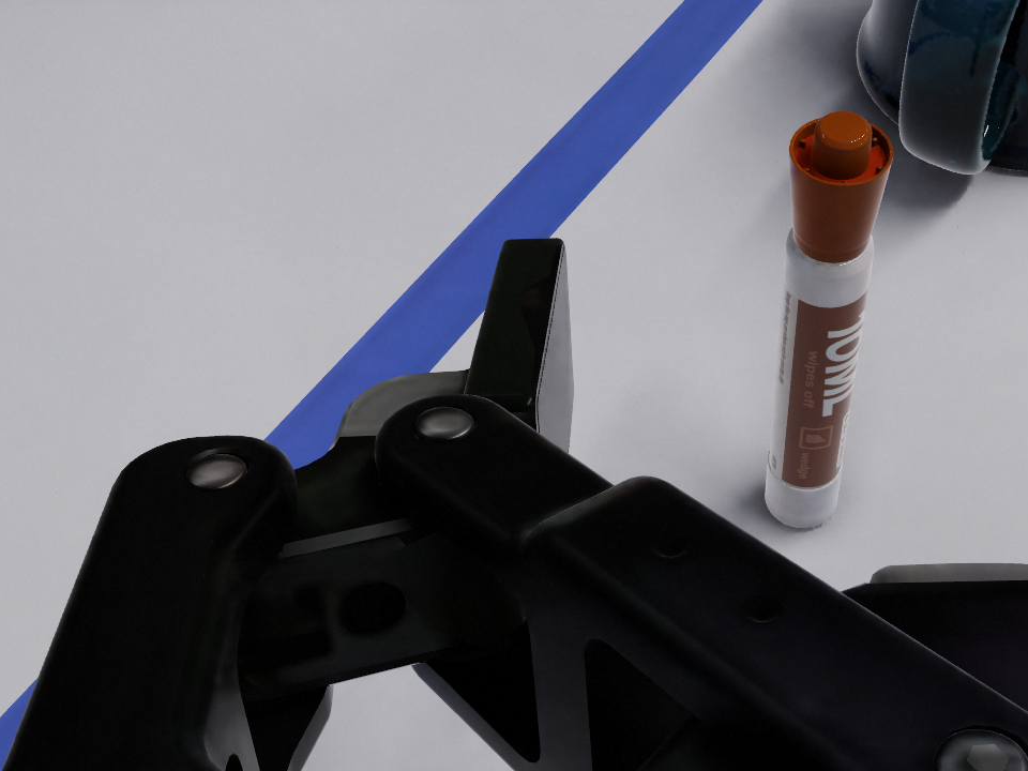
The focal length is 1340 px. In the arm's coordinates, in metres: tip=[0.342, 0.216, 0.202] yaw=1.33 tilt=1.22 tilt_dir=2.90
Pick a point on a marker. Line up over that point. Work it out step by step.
Marker: at (815, 444)
Spot straight below the gripper: (820, 752)
Gap right in the image ≈ 0.000 m
Gap up in the image ≈ 0.058 m
Image right, in the arm's axes = (cos(yaw), sin(yaw)) = (cos(1.33), sin(1.33)) = (0.238, 0.971)
Image up, in the arm's axes = (-sin(yaw), cos(yaw)) = (-0.971, 0.238)
Move = gap right × image right + gap up × image up = 0.000 × (0.238, 0.971) + 0.058 × (-0.971, 0.238) = (-0.056, 0.014) m
Target = tip + move = (0.342, 0.216) + (-0.056, 0.014) = (0.286, 0.230) m
Distance to move = √((-0.056)² + 0.014²) = 0.058 m
Lined up to begin with (within 0.02 m)? 0.058 ≥ 0.02, so no
